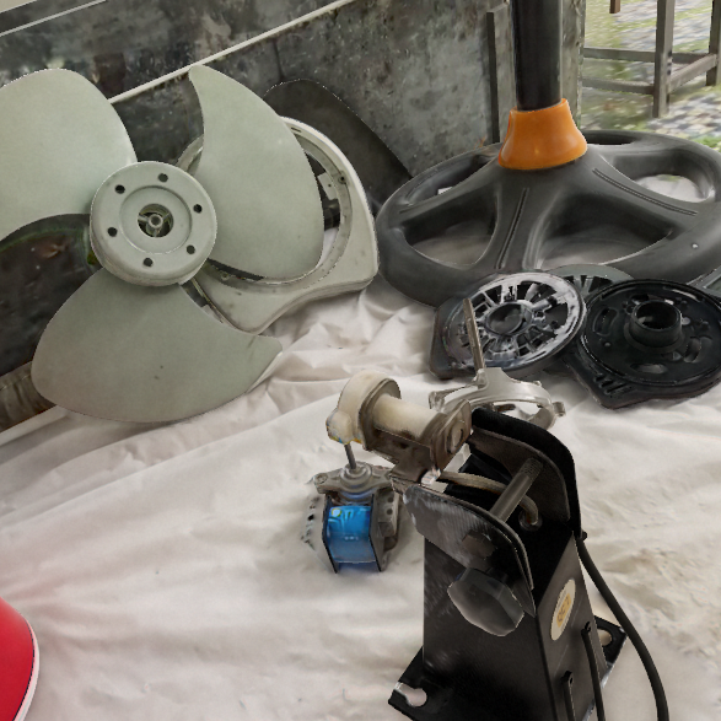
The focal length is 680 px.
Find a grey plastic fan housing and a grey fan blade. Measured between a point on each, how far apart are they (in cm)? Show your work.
Grey plastic fan housing: at (334, 276), depth ≈ 72.1 cm
Grey fan blade: at (247, 165), depth ≈ 67.6 cm
Offset across the image ≈ 13.7 cm
Depth offset = 72.1 - 67.6 = 4.5 cm
Total distance = sqrt(offset across the image^2 + depth offset^2) = sqrt(13.7^2 + 4.5^2) = 14.4 cm
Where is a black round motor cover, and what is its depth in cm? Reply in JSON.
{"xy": [683, 342], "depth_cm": 53.9}
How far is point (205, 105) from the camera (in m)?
0.66
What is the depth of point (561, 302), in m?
0.59
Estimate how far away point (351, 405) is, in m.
0.30
